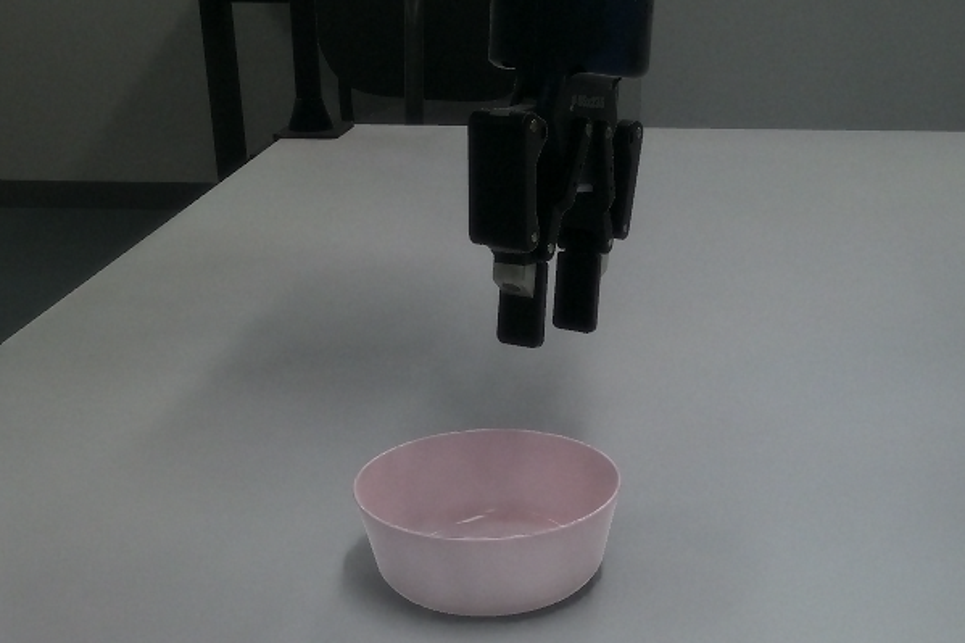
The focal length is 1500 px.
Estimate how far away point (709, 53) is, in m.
2.087
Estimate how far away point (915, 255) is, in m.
1.171
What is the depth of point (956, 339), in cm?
98.7
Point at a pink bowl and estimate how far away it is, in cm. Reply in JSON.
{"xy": [424, 510], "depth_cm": 71.5}
